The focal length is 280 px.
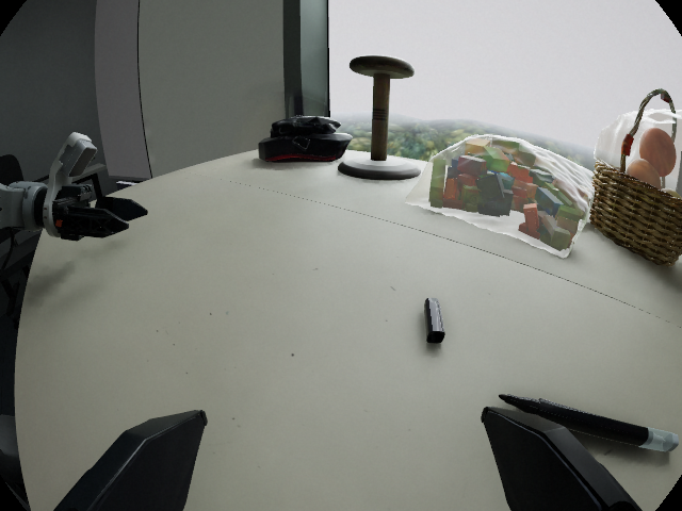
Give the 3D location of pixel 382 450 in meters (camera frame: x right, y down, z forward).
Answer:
(0.018, 0.087, 0.103)

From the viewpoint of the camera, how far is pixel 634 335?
133mm

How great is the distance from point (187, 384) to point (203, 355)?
2.3 centimetres

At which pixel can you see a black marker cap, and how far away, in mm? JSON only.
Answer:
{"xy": [432, 318], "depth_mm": 163}

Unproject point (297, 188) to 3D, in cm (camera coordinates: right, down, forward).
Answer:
(-6.9, -10.6, 43.3)

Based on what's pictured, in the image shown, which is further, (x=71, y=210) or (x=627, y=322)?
(x=71, y=210)

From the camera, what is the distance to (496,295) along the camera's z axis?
196 mm

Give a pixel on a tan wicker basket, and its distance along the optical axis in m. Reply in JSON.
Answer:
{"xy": [643, 230], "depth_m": 0.227}

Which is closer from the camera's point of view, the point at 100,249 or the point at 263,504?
the point at 263,504

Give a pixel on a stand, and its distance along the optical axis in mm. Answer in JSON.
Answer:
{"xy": [403, 69], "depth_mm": 401}

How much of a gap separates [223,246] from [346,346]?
0.177 metres

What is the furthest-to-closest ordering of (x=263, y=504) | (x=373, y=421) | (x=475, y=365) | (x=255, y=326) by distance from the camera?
1. (x=255, y=326)
2. (x=475, y=365)
3. (x=373, y=421)
4. (x=263, y=504)

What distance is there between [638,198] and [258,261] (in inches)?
19.70

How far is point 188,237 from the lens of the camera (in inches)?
11.35

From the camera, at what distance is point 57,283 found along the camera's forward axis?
201 millimetres

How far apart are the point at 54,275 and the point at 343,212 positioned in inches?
15.24

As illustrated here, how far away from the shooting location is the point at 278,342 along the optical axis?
0.162 meters

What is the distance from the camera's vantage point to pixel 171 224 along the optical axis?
327 millimetres

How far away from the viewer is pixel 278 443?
0.105 m

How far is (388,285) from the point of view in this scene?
21.1 cm
